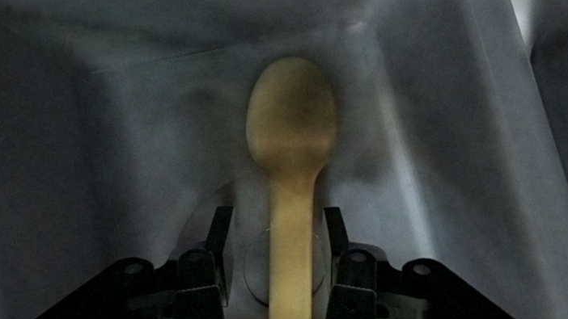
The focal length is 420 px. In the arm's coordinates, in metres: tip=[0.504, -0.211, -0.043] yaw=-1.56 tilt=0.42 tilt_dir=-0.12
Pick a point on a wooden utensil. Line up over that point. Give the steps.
Wooden utensil: at (295, 87)
Going straight down, the gripper lands at: (277, 225)
Gap right in the picture ≈ 0.009 m
Gap up in the picture ≈ 0.063 m
Picture right, in the arm's axes = (cos(yaw), sin(yaw)) = (cos(-1.56), sin(-1.56)) = (0.011, -1.000)
Picture up, in the arm's axes = (-sin(yaw), cos(yaw)) = (1.000, 0.011)
Move = gap right × picture right + gap up × picture up = 0.009 × (0.011, -1.000) + 0.063 × (1.000, 0.011) = (0.063, -0.008) m
Target = tip + move = (0.504, -0.211) + (0.063, -0.008) = (0.567, -0.219) m
Length of the move = √(0.063² + (-0.008)²) = 0.064 m
Lined up to begin with (within 0.02 m)? 0.064 ≥ 0.02, so no
